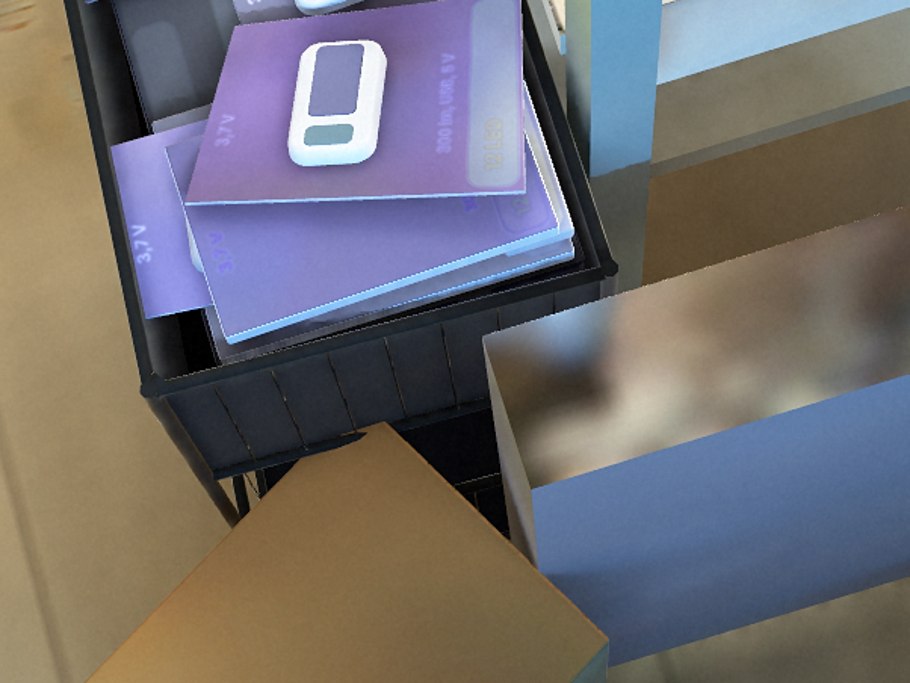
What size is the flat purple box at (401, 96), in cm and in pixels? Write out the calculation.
Real span ≈ 18.7 cm
Endpoints: (213, 103), (522, 92)
Span in pixels = sqrt((522 - 213)^2 + (103 - 92)^2) = 309 px
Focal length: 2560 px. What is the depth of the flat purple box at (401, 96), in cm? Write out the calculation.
Depth = focal length * real span / span in pixels = 2560 * 18.7 / 309 = 154.9 cm
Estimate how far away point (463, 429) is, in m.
2.190
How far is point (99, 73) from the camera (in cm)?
158.5
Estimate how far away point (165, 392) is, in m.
1.480
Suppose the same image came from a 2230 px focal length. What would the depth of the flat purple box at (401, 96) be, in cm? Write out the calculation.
Depth = focal length * real span / span in pixels = 2230 * 18.7 / 309 = 135.0 cm
